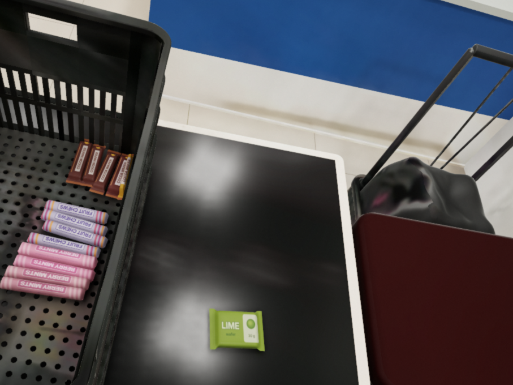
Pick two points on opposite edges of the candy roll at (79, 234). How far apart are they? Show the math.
Real size ≈ 11.0 cm
Edge pixels: (43, 224), (106, 243)
Apparent size = √((106 - 43)² + (243 - 224)²) = 66 px
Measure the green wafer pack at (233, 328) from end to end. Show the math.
Real size ≈ 9.4 cm
Edge pixels: (209, 328), (262, 330)
Apparent size = √((262 - 209)² + (330 - 328)²) = 53 px
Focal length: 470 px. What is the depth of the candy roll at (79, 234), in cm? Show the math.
Distance = focal length × real size / apparent size = 470 × 11.0 / 66 = 78.3 cm
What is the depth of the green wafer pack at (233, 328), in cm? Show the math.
Distance = focal length × real size / apparent size = 470 × 9.4 / 53 = 83.4 cm
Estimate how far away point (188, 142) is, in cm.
103.3
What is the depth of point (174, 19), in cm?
189.8
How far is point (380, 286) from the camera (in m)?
1.027
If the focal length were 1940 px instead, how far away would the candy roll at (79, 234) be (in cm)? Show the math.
Distance = focal length × real size / apparent size = 1940 × 11.0 / 66 = 323.3 cm
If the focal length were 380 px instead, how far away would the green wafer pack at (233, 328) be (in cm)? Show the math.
Distance = focal length × real size / apparent size = 380 × 9.4 / 53 = 67.4 cm
